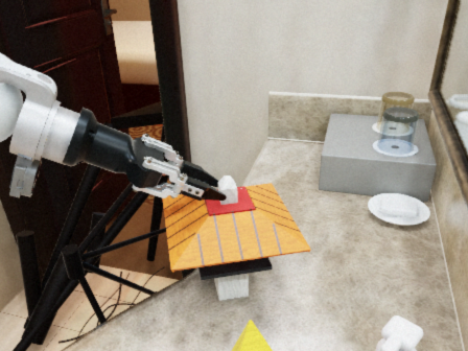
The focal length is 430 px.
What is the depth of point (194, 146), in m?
1.264
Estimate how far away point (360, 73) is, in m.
1.019
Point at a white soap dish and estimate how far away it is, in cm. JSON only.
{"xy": [424, 215], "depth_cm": 79.4}
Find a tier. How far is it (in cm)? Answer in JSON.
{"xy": [248, 214], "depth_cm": 54.3}
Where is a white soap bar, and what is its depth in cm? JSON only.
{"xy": [390, 209], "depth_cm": 80.1}
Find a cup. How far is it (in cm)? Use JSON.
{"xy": [393, 119], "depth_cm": 82.4}
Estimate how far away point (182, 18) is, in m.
1.080
